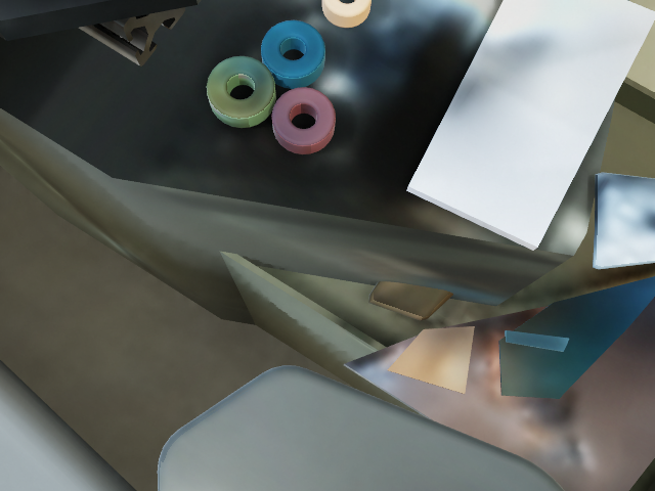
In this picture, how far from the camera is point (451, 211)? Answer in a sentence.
That's 40.9 centimeters.

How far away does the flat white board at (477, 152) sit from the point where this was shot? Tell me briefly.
Depth: 41.1 centimeters.

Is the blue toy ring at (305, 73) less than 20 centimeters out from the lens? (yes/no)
No.

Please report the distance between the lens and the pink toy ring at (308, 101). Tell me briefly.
Close to 40.8 centimeters.

